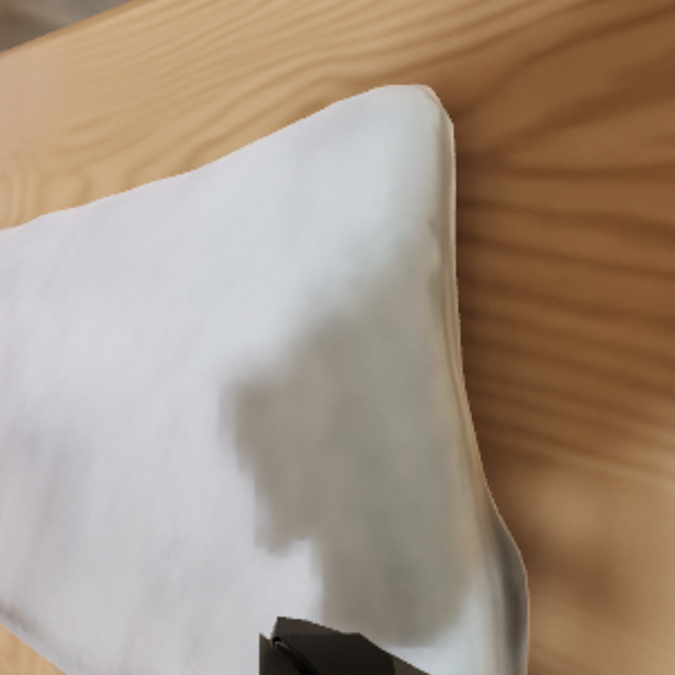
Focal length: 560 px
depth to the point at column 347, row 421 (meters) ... 0.15
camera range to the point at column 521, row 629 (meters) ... 0.18
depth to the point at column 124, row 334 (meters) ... 0.18
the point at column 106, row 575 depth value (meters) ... 0.20
